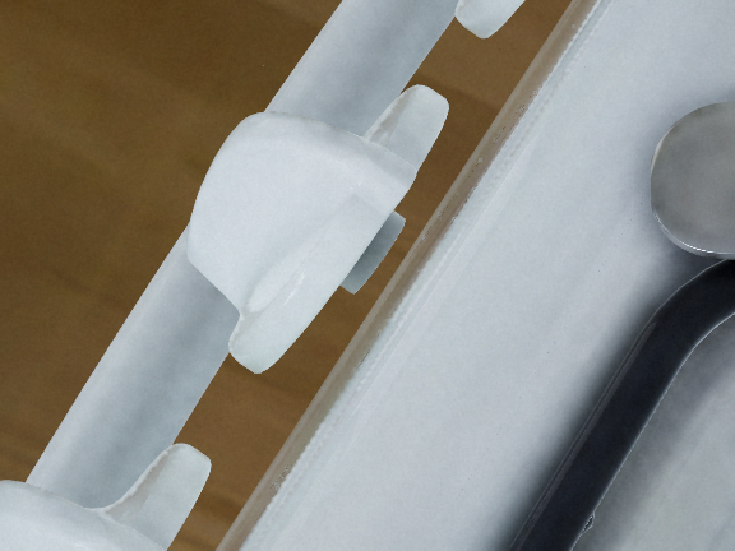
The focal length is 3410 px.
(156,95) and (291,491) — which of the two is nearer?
(291,491)

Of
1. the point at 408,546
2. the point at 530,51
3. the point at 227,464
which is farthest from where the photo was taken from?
the point at 530,51

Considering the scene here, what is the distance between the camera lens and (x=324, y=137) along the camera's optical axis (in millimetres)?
494

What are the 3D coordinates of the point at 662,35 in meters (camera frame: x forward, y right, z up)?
(0.465, 0.040, 0.033)

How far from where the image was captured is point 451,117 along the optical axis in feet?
5.12

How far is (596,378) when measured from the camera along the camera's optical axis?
439 millimetres

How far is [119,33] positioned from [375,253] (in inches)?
43.09

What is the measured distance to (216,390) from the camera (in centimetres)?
149.5

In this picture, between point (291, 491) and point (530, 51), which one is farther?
point (530, 51)

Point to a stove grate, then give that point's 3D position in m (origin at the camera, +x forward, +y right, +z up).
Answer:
(610, 413), at (0.433, 0.031, -0.018)

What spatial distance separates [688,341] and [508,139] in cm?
6.2

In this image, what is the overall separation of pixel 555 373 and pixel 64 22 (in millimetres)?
1180

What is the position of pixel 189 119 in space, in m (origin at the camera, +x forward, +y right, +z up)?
(1.568, -0.082, 0.072)

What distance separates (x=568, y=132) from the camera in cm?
45.9

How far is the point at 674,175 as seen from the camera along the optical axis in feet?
1.46

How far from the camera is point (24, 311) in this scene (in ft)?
4.99

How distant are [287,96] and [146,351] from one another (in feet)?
0.20

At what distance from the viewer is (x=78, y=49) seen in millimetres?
1592
